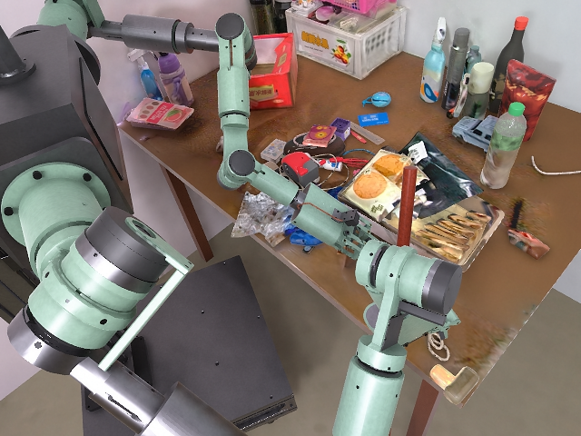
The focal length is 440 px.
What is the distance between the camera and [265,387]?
1241 millimetres

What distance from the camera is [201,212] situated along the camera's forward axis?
1963 millimetres

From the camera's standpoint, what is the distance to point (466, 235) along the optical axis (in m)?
0.910

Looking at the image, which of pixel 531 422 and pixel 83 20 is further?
pixel 531 422

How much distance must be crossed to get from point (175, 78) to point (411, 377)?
4.265 feet

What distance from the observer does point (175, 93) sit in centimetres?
142.6

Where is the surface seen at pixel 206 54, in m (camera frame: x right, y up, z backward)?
(-0.302, 0.589, -1.578)

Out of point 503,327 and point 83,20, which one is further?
point 83,20

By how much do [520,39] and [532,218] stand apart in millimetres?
473

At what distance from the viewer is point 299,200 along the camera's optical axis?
840 millimetres

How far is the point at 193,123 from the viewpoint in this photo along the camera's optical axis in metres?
1.415

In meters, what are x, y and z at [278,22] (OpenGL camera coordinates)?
(-0.045, 0.716, -1.607)

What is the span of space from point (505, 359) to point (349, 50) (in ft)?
3.965

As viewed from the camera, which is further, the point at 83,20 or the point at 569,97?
the point at 569,97

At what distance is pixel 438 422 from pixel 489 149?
37.35 inches

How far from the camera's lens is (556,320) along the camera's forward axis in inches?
64.86

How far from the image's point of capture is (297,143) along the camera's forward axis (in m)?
1.199

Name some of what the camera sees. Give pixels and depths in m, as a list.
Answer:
- white crate (374, 42): 1.422 m
- purple water bottle (167, 64): 1.363 m
